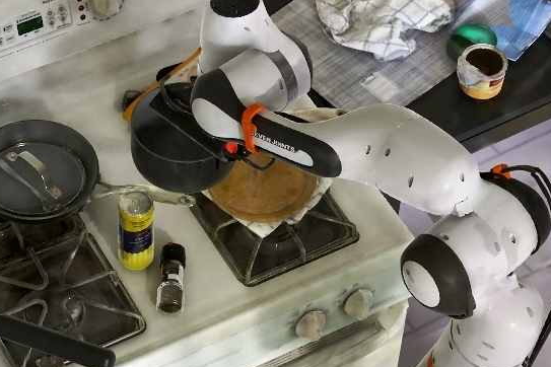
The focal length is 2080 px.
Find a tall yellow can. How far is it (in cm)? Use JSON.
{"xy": [134, 247], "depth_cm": 325.6}
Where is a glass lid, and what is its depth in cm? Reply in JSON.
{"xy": [25, 185], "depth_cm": 331.6}
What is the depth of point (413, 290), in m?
2.643
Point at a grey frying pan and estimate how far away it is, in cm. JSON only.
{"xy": [12, 137], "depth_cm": 339.0}
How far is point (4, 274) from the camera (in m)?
3.310
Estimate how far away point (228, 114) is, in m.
2.775
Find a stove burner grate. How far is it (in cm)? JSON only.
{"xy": [345, 221], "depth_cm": 334.6}
